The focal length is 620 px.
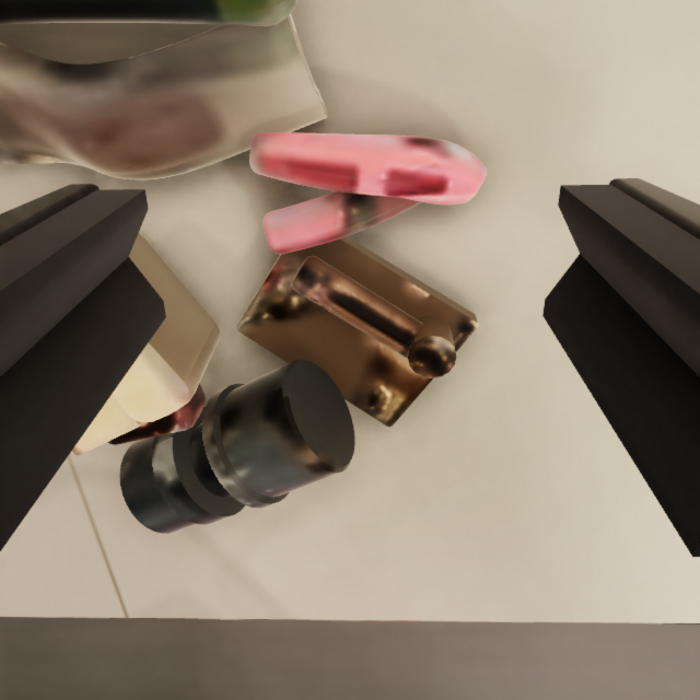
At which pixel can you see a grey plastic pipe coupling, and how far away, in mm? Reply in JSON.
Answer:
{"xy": [174, 473], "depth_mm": 160}

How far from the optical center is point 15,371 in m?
0.067

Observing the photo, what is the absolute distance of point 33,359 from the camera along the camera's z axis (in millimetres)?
71

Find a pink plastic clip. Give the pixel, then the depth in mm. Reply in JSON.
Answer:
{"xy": [419, 166], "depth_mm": 139}

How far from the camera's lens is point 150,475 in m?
0.165

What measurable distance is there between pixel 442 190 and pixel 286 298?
0.049 metres

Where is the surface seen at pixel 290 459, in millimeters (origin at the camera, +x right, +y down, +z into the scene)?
(-14, 26, 148)

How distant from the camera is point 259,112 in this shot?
0.134m

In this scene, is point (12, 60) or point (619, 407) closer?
point (619, 407)

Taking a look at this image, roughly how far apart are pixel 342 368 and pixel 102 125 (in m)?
0.083

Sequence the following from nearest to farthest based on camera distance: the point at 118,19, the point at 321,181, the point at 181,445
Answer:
the point at 118,19 < the point at 321,181 < the point at 181,445

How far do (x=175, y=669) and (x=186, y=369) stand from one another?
0.405 ft

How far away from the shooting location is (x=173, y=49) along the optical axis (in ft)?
0.389

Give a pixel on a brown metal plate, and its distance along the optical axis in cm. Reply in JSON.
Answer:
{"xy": [319, 311], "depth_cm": 16.3}

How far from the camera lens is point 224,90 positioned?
12.6 centimetres

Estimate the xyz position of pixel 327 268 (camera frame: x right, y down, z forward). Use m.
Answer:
(-0.005, -0.020, 0.151)

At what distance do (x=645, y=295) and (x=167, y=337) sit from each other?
10.5 cm

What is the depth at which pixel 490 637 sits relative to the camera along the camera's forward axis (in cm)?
2.3

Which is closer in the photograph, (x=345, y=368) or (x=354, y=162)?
(x=354, y=162)

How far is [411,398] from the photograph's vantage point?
17.4 cm
